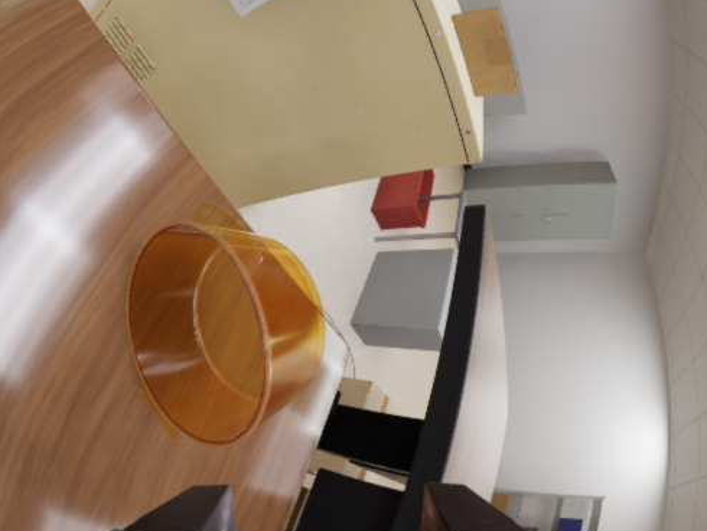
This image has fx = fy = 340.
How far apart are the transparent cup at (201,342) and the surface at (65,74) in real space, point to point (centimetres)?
roughly 14.8 cm
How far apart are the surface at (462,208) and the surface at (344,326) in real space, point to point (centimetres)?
roughly 83.0 cm
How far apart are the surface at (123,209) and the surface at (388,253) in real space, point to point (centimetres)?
roughly 166.4 cm
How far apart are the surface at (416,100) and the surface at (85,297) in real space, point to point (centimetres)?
roughly 51.4 cm
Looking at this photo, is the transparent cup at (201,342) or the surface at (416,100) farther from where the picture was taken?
The surface at (416,100), by depth.
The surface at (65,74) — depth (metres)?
About 0.095 m.
